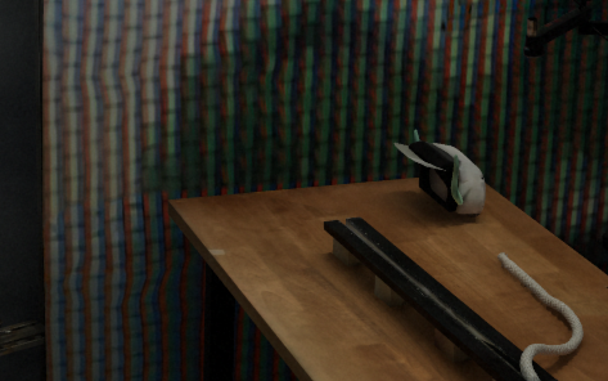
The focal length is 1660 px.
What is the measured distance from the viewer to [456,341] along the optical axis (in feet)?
7.660

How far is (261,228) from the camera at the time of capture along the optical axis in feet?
9.360

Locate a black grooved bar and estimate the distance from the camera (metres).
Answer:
[397, 277], 2.524 metres

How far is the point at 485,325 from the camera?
237.7cm

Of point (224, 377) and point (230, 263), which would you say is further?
point (224, 377)

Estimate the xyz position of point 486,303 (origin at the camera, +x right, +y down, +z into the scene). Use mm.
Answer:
(285, 176, 2590)

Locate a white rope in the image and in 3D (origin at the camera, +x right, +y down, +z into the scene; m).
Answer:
(577, 331), at (0.408, 0.210, 2.467)

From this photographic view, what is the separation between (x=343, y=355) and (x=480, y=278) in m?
0.379

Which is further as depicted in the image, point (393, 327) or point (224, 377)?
point (224, 377)

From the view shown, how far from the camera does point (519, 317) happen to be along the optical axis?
2544 mm

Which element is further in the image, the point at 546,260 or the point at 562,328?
the point at 546,260

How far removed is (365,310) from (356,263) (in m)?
0.176

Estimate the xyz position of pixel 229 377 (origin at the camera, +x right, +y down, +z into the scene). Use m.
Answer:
(-0.135, 0.339, 3.008)

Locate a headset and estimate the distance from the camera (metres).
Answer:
[454,195], 2.868 metres

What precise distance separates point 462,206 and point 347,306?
0.428 m

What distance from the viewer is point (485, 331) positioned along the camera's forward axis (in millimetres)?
2357

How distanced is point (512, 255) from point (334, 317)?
0.409m

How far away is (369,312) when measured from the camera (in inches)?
100.04

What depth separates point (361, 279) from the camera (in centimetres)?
265.8

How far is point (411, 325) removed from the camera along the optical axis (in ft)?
8.210
